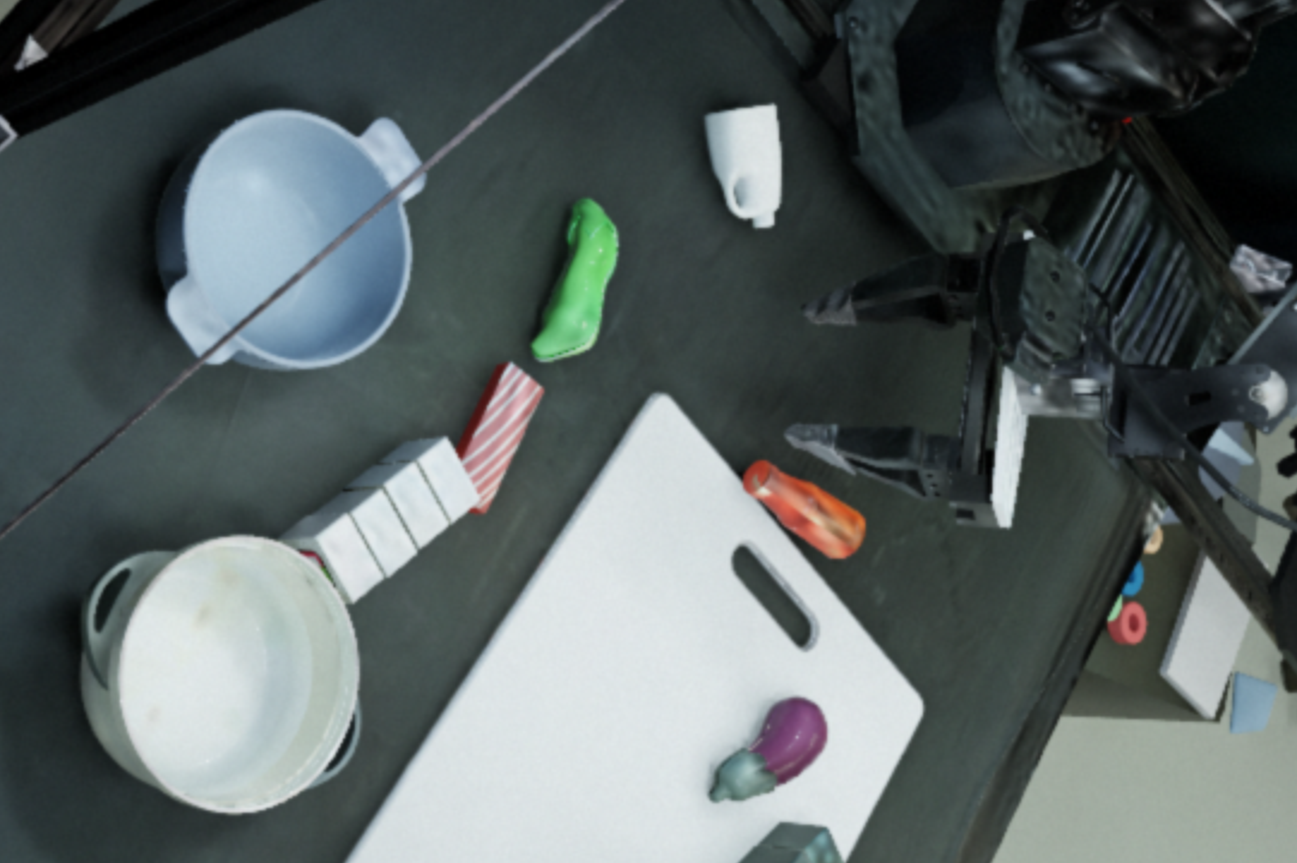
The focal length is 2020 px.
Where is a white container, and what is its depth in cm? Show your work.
Location: (727, 133)
Endpoints: (738, 107), (755, 227)
Apparent span = √((755 - 738)² + (227 - 107)²) = 121 px
True span ≈ 7.0 cm
Distance from the camera = focal length · true span / apparent span = 2020 · 7.0 / 121 = 116.9 cm
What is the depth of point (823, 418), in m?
1.191
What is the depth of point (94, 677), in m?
0.864
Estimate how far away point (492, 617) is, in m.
1.031
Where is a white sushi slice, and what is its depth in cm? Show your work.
Location: (408, 490)
Endpoints: (369, 469), (444, 529)
Apparent span = √((444 - 369)² + (529 - 469)²) = 96 px
True span ≈ 4.7 cm
Distance from the camera = focal length · true span / apparent span = 2020 · 4.7 / 96 = 98.9 cm
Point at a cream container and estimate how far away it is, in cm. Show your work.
Location: (243, 677)
Endpoints: (81, 674), (359, 674)
Apparent span = 359 - 81 = 278 px
True span ≈ 12.3 cm
Distance from the camera = focal length · true span / apparent span = 2020 · 12.3 / 278 = 89.4 cm
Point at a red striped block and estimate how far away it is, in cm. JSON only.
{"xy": [490, 439], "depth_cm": 102.5}
